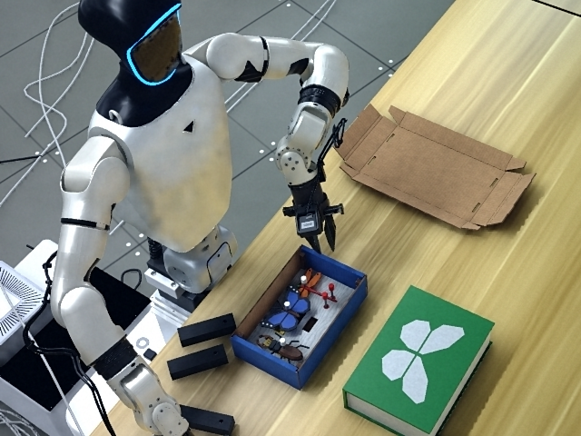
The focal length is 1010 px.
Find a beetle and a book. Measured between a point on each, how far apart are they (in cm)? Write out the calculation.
Beetle: at (291, 352), depth ≈ 163.4 cm
Book: at (408, 378), depth ≈ 155.0 cm
Gap in the image plane ≈ 18.0 cm
Depth gap = 163.4 − 155.0 = 8.4 cm
Straight-line distance = √(gap in the image plane² + depth gap²) = √(18.0² + 8.4²) = 19.9 cm
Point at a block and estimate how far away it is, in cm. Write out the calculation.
Position in the image: (207, 356)
Opposite edges: (168, 371), (225, 353)
Apparent span = √((225 − 168)² + (371 − 353)²) = 60 px
Actual span ≈ 9.6 cm
Depth = focal length × actual span ÷ apparent span = 1010 × 9.6 ÷ 60 = 161.6 cm
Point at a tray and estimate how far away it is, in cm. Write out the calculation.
Position in the image: (283, 281)
Opposite edges: (261, 369), (337, 260)
Apparent span = √((337 − 261)² + (369 − 260)²) = 133 px
Actual span ≈ 22.3 cm
Depth = focal length × actual span ÷ apparent span = 1010 × 22.3 ÷ 133 = 169.3 cm
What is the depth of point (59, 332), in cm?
238.1
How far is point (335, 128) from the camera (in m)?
1.568
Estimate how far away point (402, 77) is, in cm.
204.3
